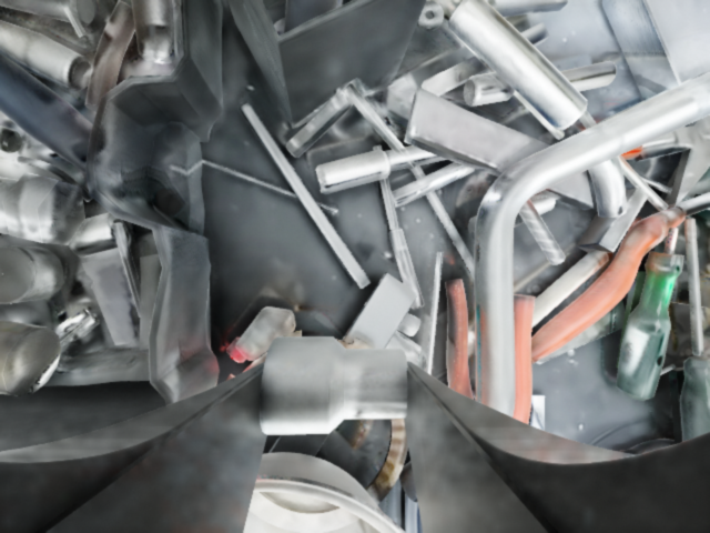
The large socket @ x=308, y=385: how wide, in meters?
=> 0.027 meters.
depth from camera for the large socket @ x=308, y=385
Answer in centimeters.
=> 10.6 centimeters.
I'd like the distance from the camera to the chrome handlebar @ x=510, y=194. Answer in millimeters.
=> 221 millimeters.
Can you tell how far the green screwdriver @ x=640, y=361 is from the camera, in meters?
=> 0.257 meters.
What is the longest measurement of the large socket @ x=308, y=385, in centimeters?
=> 4.1 centimeters.
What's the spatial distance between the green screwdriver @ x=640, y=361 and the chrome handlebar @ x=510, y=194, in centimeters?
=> 15.1 centimeters.
